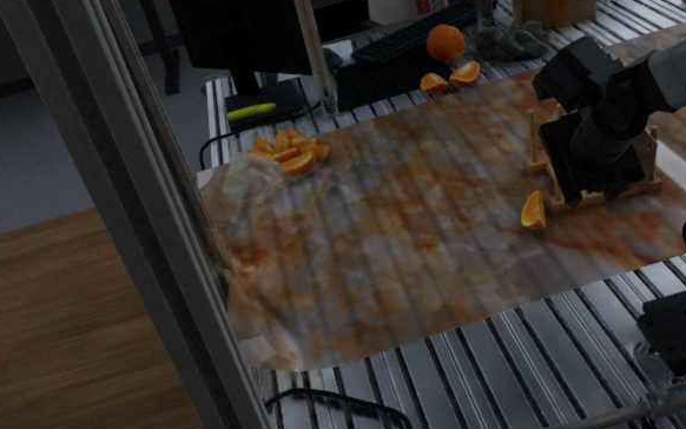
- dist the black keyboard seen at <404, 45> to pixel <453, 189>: 0.57 m
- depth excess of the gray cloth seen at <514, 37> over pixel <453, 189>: 0.35 m
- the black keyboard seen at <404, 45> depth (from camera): 1.61 m
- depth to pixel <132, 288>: 2.41 m
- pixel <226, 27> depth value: 1.52 m
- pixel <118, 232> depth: 0.31 m
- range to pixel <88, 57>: 0.26 m
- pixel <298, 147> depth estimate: 1.33 m
